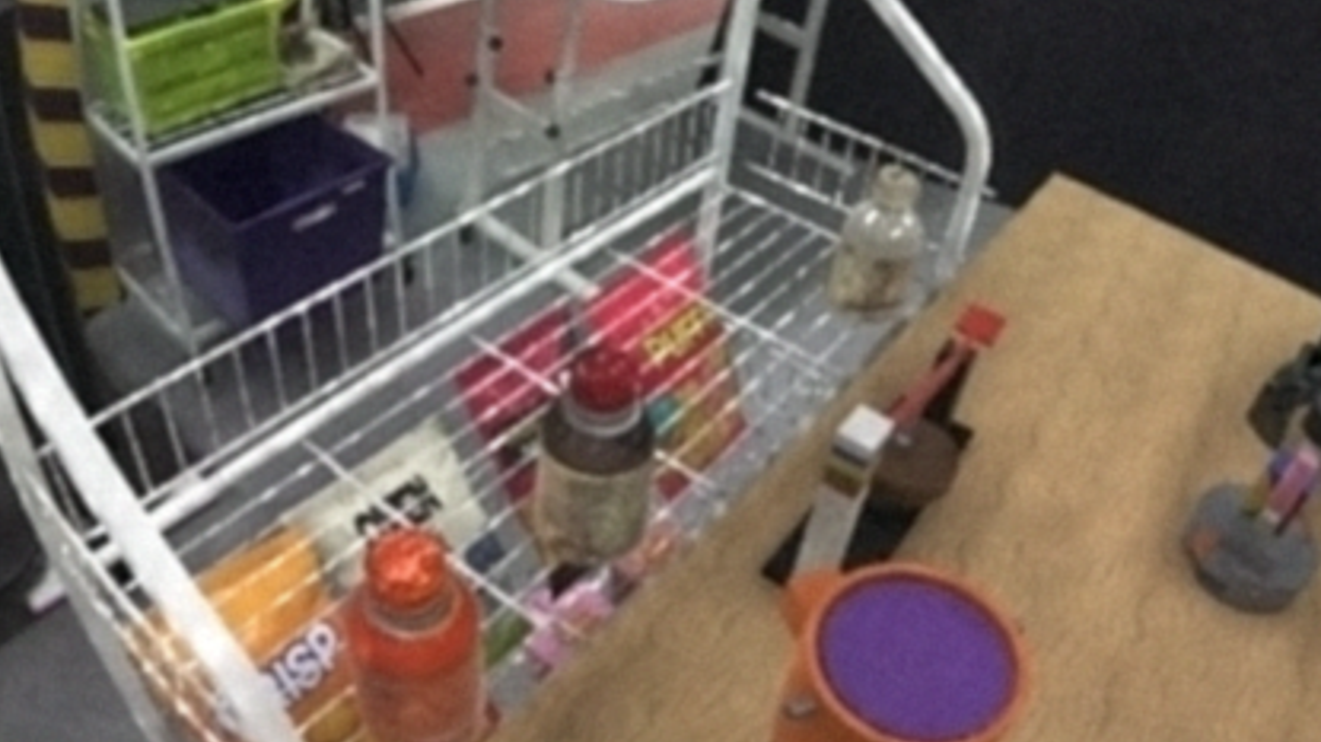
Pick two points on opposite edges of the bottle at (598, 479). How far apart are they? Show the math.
True span ≈ 6.4 cm
Edges: (538, 473), (651, 486)
Span in pixels = √((651 - 538)² + (486 - 473)²) = 114 px
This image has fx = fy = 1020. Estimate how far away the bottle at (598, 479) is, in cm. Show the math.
Distance from the camera = focal length × true span / span in pixels = 1020 × 6.4 / 114 = 57.3 cm
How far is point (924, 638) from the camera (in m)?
0.309
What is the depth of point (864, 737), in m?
0.273
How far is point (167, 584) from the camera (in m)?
0.300
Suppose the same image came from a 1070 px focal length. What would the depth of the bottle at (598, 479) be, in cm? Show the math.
Distance from the camera = focal length × true span / span in pixels = 1070 × 6.4 / 114 = 60.1 cm
